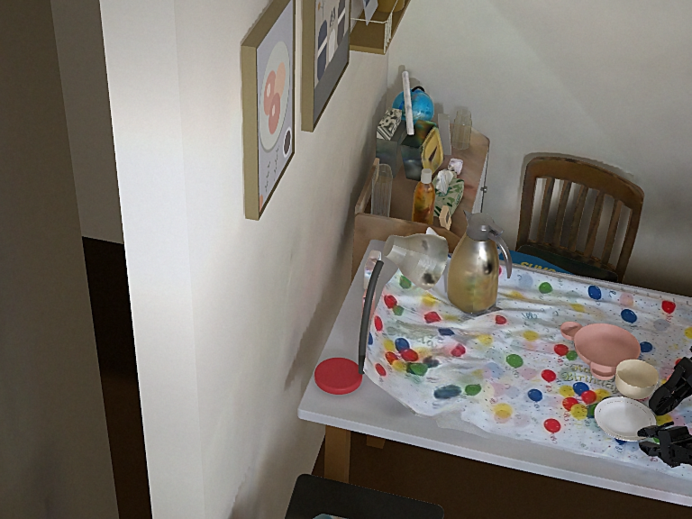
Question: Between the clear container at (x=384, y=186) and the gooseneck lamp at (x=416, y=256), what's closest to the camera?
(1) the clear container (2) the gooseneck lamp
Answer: 2

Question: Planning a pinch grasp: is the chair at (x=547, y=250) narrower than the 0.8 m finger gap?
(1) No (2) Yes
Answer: 2

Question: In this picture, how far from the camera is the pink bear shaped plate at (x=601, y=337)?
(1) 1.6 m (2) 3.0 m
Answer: 2

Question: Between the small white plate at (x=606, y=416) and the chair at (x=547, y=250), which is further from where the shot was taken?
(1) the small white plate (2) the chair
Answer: 2

